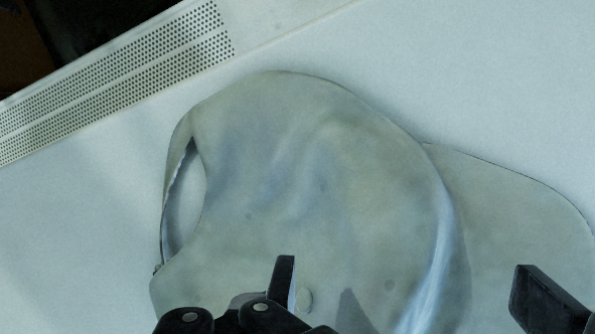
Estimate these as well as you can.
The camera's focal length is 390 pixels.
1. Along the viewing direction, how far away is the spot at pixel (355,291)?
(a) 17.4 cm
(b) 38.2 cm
(a) 17.4 cm
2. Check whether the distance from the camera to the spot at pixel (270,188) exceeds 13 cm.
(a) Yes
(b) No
(a) Yes
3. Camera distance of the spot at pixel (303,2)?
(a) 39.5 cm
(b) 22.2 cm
(a) 39.5 cm
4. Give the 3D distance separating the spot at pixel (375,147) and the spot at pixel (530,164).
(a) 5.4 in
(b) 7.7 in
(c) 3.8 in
(c) 3.8 in
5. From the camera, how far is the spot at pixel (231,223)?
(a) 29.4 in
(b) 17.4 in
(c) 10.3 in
(c) 10.3 in
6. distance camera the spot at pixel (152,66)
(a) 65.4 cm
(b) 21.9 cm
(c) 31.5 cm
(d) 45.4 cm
(d) 45.4 cm
